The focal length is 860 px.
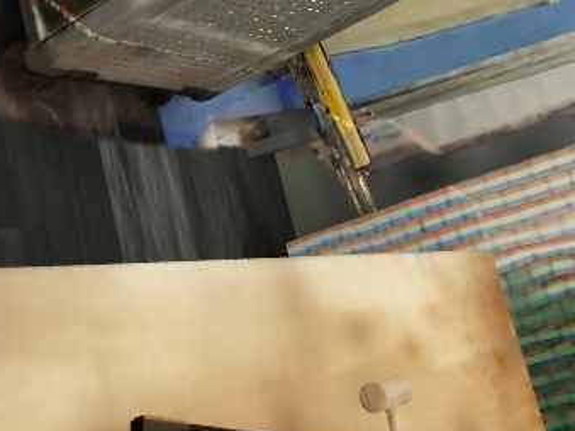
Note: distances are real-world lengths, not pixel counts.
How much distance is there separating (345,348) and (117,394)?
0.37 metres

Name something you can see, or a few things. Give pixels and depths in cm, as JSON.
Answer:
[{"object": "wooden mallet", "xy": [382, 401], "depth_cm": 81.9}]

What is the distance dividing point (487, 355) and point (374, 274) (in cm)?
31.2

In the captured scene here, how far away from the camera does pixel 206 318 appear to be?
2.790ft

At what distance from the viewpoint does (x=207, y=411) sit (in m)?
0.81

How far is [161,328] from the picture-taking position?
0.80 m

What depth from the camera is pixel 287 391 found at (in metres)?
0.92

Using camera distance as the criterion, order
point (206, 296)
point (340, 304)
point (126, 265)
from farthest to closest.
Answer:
point (340, 304) → point (206, 296) → point (126, 265)

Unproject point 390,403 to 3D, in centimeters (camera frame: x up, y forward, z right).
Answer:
(-17.7, 82.9, 9.7)

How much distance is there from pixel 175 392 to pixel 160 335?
2.10 inches

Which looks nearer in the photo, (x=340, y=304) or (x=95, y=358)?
(x=95, y=358)

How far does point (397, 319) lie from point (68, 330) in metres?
0.56

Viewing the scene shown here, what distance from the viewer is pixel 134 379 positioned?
2.465 ft

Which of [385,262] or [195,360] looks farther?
[385,262]

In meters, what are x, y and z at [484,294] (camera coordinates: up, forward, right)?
(-0.127, 1.412, 0.315)

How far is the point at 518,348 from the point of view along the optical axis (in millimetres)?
1453

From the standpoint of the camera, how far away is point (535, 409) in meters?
1.43

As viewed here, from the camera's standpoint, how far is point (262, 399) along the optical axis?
882 mm
